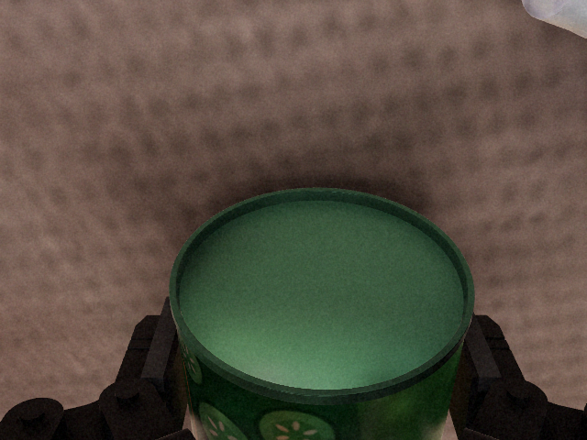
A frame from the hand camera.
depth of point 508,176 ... 7.4in
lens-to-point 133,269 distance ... 8.3in
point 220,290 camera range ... 6.1in
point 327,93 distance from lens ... 6.7in
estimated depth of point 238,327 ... 5.7in
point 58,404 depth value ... 5.6in
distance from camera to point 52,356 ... 9.4in
